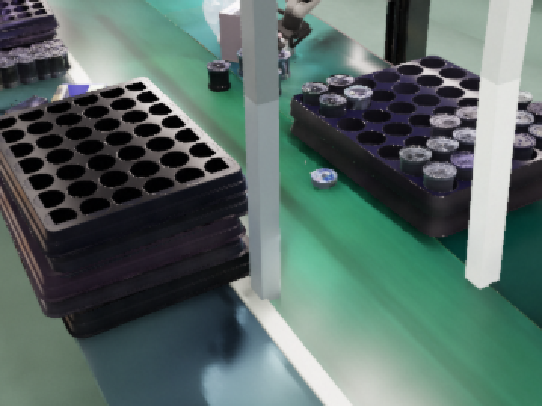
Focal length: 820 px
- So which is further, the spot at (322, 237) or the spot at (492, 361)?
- the spot at (322, 237)
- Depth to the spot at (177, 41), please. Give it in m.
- 2.81 meters
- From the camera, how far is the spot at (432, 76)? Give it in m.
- 2.27 meters
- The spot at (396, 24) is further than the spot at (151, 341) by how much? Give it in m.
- 1.23 meters
